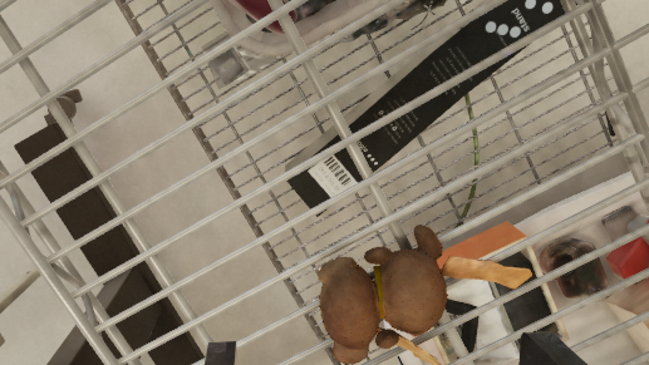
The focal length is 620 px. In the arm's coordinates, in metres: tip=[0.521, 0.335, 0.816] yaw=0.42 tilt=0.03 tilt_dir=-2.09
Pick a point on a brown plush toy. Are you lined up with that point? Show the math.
Brown plush toy: at (359, 302)
Going straight down, the gripper lands at: (293, 108)
Offset right in the image ≈ 0.008 m
Offset up in the image ≈ -0.020 m
Image right, in the arm's axes = (cos(yaw), sin(yaw)) = (cos(0.42), sin(0.42)) = (0.913, 0.408)
Image up, in the arm's axes = (-sin(yaw), cos(yaw)) = (-0.408, 0.913)
Move = offset right × image right + offset up × image up = 0.008 × (0.913, 0.408) + (-0.020) × (-0.408, 0.913) = (0.015, -0.015) m
Target = tip + move = (0.521, 0.335) + (0.015, -0.015) = (0.536, 0.320) m
Length of the move = √(0.015² + (-0.015)²) = 0.021 m
Lined up (within 0.02 m)? 0.021 ≥ 0.02, so no
